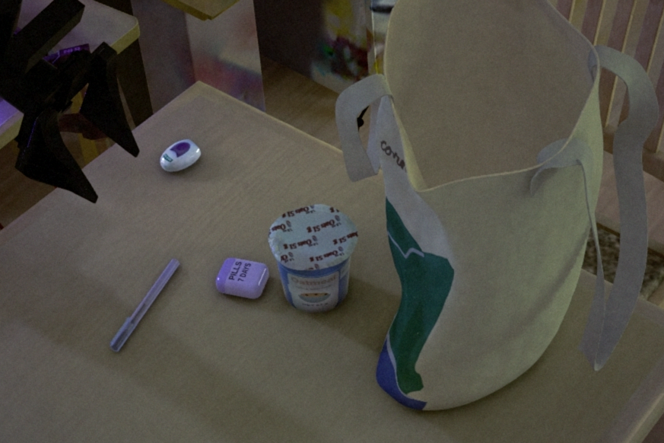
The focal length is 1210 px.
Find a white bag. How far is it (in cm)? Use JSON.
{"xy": [506, 84], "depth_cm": 129.3}
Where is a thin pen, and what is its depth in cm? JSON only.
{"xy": [139, 313], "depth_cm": 134.5}
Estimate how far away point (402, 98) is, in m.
1.251
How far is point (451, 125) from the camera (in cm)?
133.4
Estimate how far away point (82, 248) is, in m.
1.435
